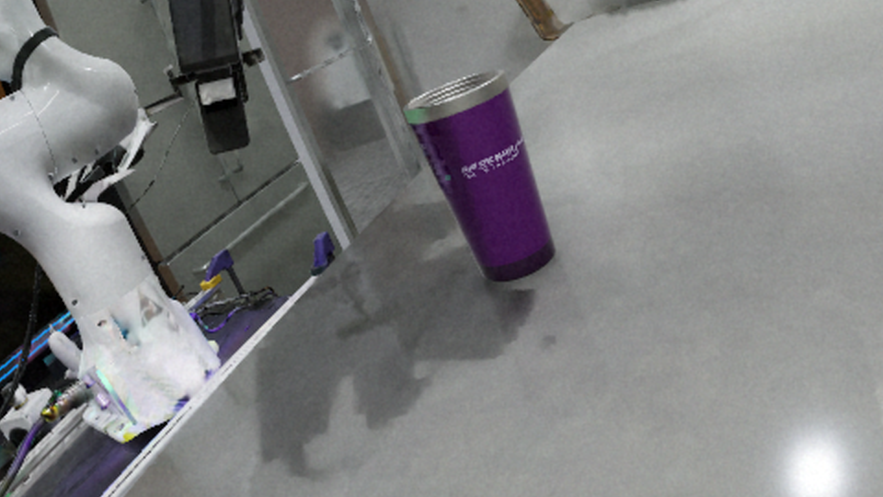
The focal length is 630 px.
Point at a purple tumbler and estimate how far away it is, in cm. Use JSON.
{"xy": [477, 192], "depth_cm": 47.3}
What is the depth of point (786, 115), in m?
0.64
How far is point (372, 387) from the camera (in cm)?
43.6
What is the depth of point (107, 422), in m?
0.61
